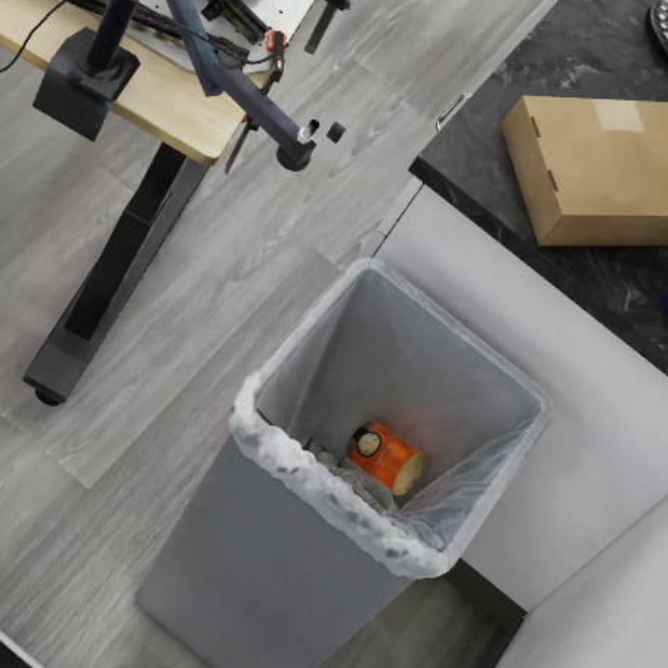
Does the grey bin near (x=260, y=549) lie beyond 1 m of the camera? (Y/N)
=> Y
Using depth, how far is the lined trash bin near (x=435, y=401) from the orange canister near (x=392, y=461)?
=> 0.12 m
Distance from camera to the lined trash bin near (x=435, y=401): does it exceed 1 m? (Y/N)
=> Y
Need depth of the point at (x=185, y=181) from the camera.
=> 3.25 m
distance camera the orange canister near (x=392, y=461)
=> 2.67 m
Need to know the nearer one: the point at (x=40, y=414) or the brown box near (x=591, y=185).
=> the brown box near (x=591, y=185)
